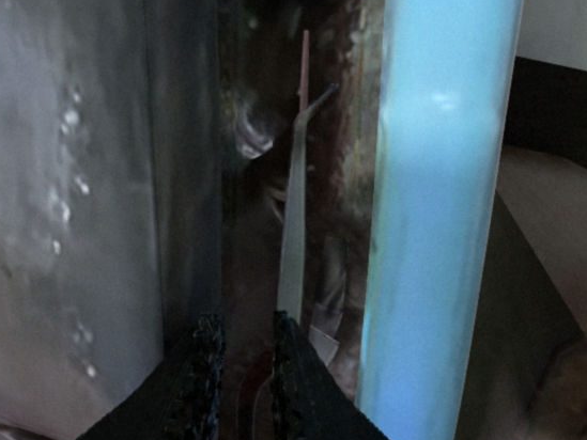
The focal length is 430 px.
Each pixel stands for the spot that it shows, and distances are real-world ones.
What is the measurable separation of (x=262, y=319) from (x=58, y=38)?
129mm

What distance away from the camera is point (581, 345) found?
118 millimetres

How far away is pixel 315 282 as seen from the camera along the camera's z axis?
0.165 m

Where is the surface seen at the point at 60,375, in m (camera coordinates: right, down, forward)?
(-0.056, 0.038, 0.102)

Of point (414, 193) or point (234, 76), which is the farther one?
point (234, 76)

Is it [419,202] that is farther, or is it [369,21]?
[369,21]

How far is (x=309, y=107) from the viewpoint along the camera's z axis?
5.39 inches

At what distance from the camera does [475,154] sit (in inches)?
3.42

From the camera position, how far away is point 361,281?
0.523 feet

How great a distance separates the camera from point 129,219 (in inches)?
3.28

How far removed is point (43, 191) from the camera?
88mm

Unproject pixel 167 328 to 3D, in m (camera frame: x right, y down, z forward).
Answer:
(-0.027, 0.023, 0.090)

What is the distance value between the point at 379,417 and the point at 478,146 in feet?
0.229

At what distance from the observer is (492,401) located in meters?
0.160

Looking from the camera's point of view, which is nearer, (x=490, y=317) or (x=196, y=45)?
(x=196, y=45)

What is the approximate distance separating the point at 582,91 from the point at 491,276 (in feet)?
1.694

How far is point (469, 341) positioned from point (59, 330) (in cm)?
9.5
